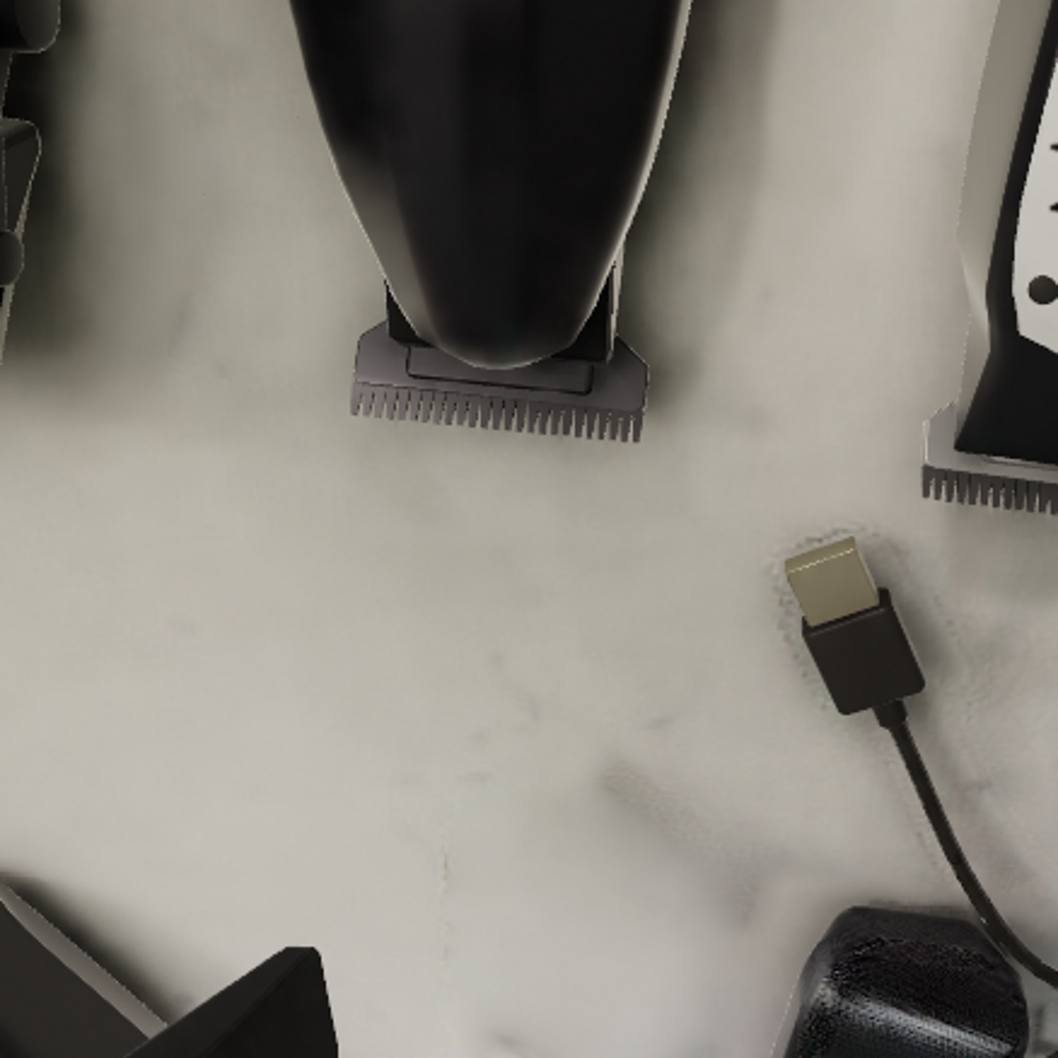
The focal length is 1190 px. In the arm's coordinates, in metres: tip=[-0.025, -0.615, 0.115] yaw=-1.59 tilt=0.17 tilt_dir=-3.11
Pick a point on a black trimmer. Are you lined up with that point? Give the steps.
Black trimmer: at (573, 73)
Spot straight below the gripper: (743, 478)
Gap right in the picture ≈ -0.016 m
Gap up in the picture ≈ 0.067 m
Picture right, in the arm's axes = (cos(yaw), sin(yaw)) = (cos(-1.59), sin(-1.59)) = (-0.019, -1.000)
Picture up, in the arm's axes = (-sin(yaw), cos(yaw)) = (1.000, -0.019)
Move = gap right × picture right + gap up × picture up = -0.016 × (-0.019, -1.000) + 0.067 × (1.000, -0.019) = (0.067, 0.015) m
Goal = tip + move = (-0.025, -0.615) + (0.067, 0.015) = (0.042, -0.600) m
Length of the move = √(0.067² + 0.015²) = 0.069 m
Lined up (within 0.02 m)? 0.069 ≥ 0.02, so no
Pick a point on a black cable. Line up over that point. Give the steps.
Black cable: at (846, 648)
Spot straight below the gripper: (743, 478)
Gap right in the picture ≈ 0.017 m
Gap up in the picture ≈ -0.028 m
Picture right, in the arm's axes = (cos(yaw), sin(yaw)) = (cos(-1.59), sin(-1.59)) = (-0.019, -1.000)
Picture up, in the arm's axes = (-sin(yaw), cos(yaw)) = (1.000, -0.019)
Move = gap right × picture right + gap up × picture up = 0.017 × (-0.019, -1.000) + (-0.028) × (1.000, -0.019) = (-0.028, -0.016) m
Goal = tip + move = (-0.025, -0.615) + (-0.028, -0.016) = (-0.053, -0.631) m
Length of the move = √((-0.028)² + (-0.016)²) = 0.032 m
Lined up to begin with (within 0.02 m)? 0.032 ≥ 0.02, so no
